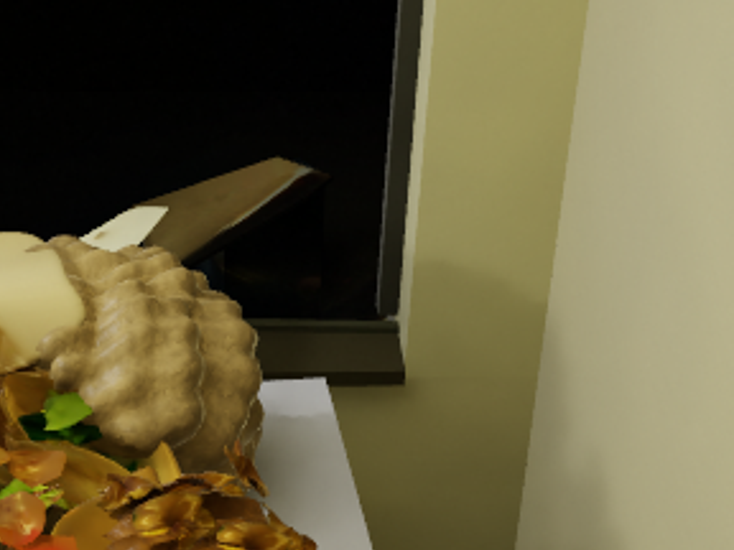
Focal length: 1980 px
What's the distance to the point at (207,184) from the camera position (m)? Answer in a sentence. From the viewpoint of this photo, the point at (207,184) is 3.70 m away.
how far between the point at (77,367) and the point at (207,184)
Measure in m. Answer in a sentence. A string stretched from the point at (77,367) to the point at (207,184) would measure 1.48 m.
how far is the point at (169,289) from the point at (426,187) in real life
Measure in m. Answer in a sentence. A straight line from the point at (426,187) to the point at (169,289) would be 0.49 m long.
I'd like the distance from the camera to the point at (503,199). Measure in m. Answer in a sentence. The camera is separated from the point at (503,199) by 2.74 m.
